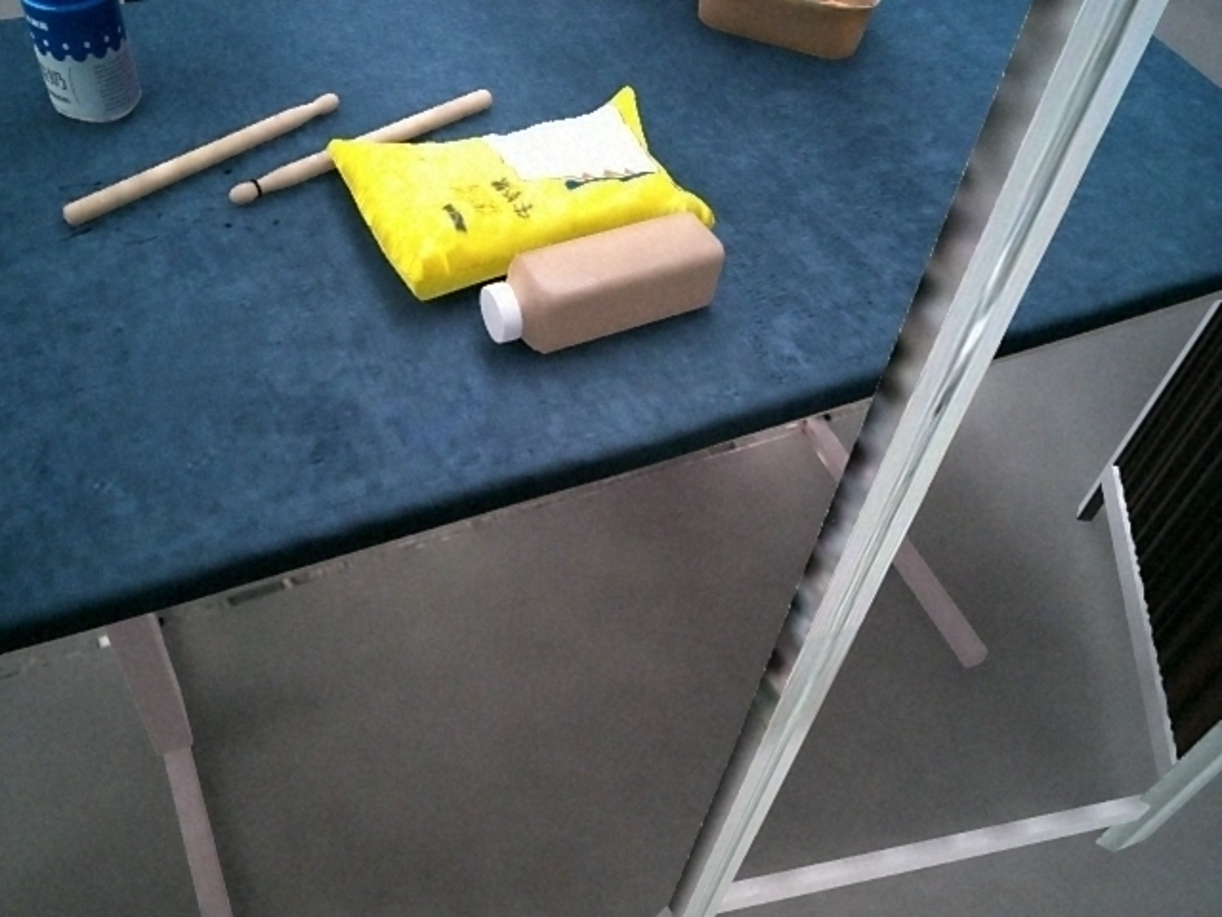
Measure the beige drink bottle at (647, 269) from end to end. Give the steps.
True size ≈ 14.9 cm
Edge pixels: (519, 307), (723, 248)
Size in pixels = √((723 - 519)² + (307 - 248)²) = 212 px
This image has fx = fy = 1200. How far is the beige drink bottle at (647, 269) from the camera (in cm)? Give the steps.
Distance from the camera = focal length × true size / size in pixels = 1200 × 14.9 / 212 = 84.3 cm
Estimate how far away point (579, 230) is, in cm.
84.0
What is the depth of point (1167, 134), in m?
1.070
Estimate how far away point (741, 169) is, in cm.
97.2
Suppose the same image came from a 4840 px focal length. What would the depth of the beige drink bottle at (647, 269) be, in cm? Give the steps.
Distance from the camera = focal length × true size / size in pixels = 4840 × 14.9 / 212 = 340.2 cm
